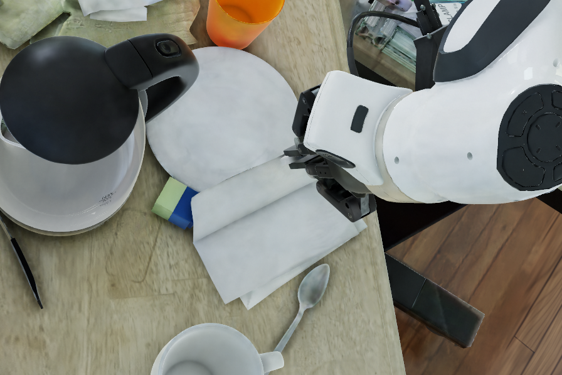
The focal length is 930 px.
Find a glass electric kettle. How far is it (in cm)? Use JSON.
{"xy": [55, 129], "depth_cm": 74.9}
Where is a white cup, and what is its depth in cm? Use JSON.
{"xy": [229, 369], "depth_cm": 89.4}
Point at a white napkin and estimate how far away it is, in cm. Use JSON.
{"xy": [258, 232], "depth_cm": 97.5}
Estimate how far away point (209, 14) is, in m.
0.99
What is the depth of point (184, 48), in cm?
84.1
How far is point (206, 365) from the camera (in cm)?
91.7
